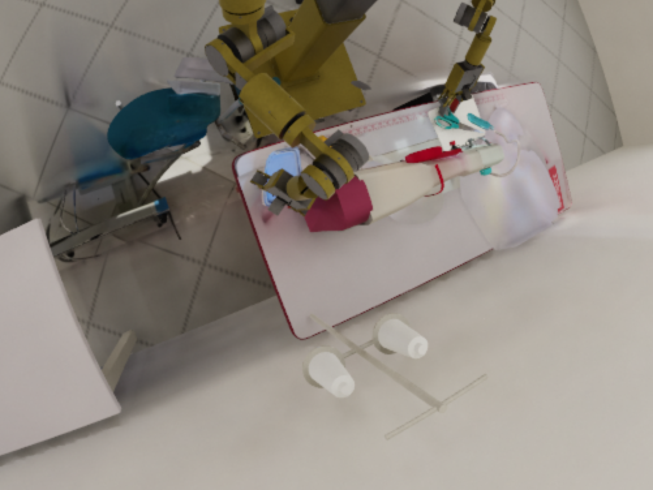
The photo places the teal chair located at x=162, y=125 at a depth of 126.4cm.
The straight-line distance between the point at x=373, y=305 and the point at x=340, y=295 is 11.0cm.
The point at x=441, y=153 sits 94.2cm from the camera.
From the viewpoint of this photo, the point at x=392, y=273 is 119.6cm away.
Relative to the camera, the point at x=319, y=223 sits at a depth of 102.4cm.
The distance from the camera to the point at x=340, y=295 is 114.6cm.
